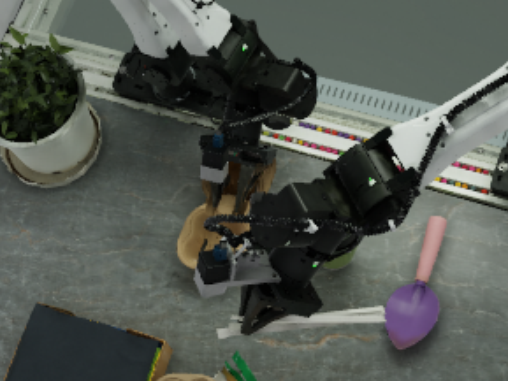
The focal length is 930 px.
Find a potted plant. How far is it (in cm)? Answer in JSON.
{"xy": [43, 95], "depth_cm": 132.1}
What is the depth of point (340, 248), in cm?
126.2
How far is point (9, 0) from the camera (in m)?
1.566
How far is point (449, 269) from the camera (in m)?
1.348
